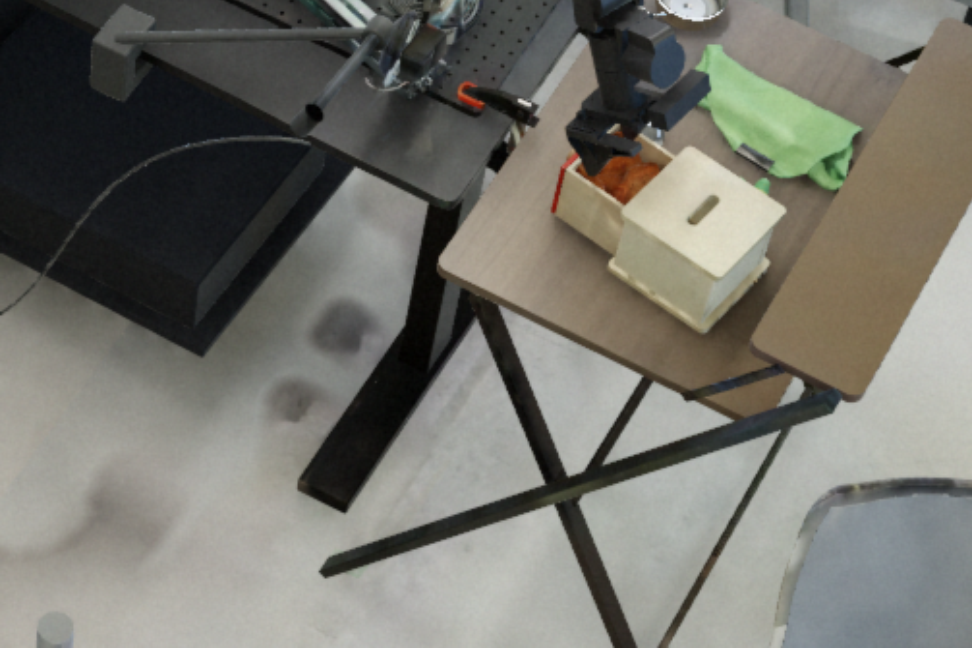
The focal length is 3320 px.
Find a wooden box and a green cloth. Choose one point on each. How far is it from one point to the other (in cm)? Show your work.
Wooden box: at (714, 213), depth ≈ 400.4 cm
Green cloth: at (785, 144), depth ≈ 421.3 cm
Gap in the image plane ≈ 13.5 cm
Depth gap = 421.3 - 400.4 = 20.9 cm
Distance = sqrt(gap in the image plane^2 + depth gap^2) = sqrt(13.5^2 + 20.9^2) = 24.9 cm
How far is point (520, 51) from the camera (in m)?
4.242
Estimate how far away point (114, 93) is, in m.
4.171
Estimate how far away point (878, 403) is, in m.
4.911
